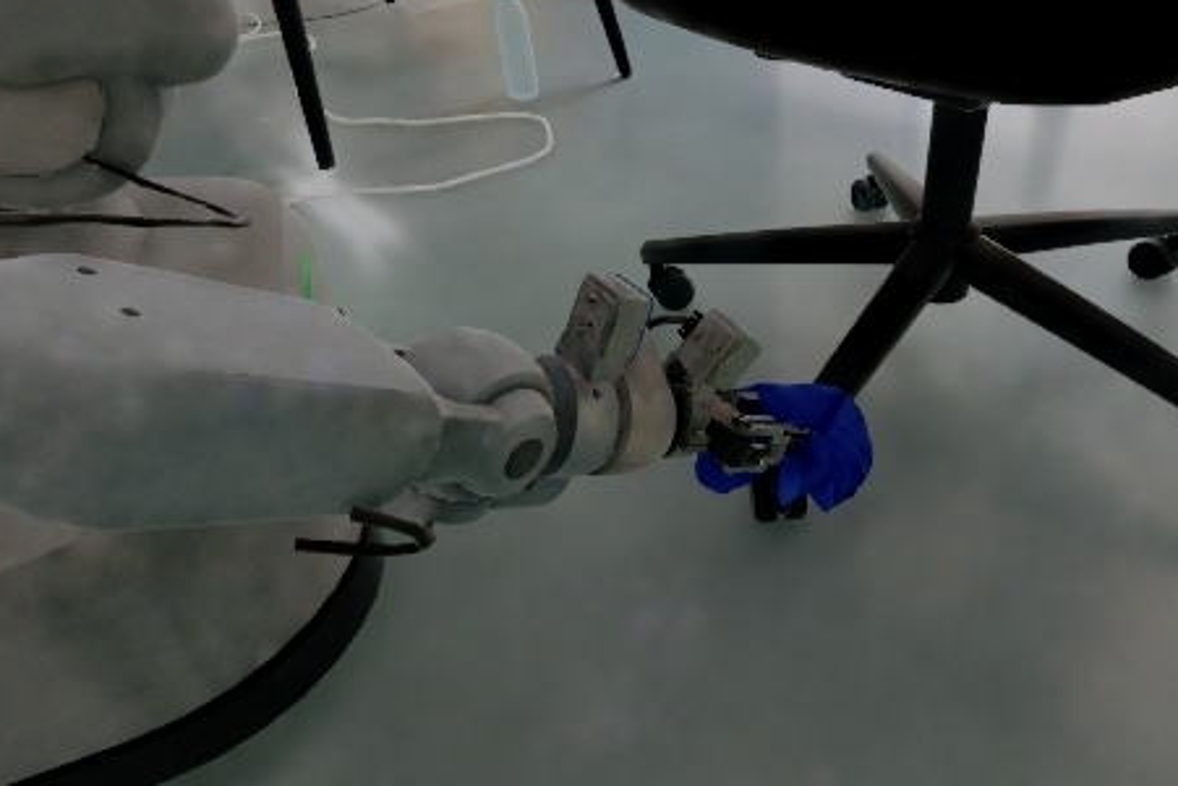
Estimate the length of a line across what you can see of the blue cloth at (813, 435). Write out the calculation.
Real size ≈ 10.6 cm
Endpoints: (795, 384), (838, 505)
Size in the image = sqrt((838 - 795)^2 + (505 - 384)^2) = 128 px
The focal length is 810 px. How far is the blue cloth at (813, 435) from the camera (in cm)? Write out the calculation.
Depth = focal length * real size / size in the image = 810 * 10.6 / 128 = 67.1 cm
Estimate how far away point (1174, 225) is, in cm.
93.6
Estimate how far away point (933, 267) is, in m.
0.801
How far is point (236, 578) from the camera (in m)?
0.496
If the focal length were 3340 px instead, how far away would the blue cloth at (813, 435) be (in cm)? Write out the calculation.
Depth = focal length * real size / size in the image = 3340 * 10.6 / 128 = 276.6 cm
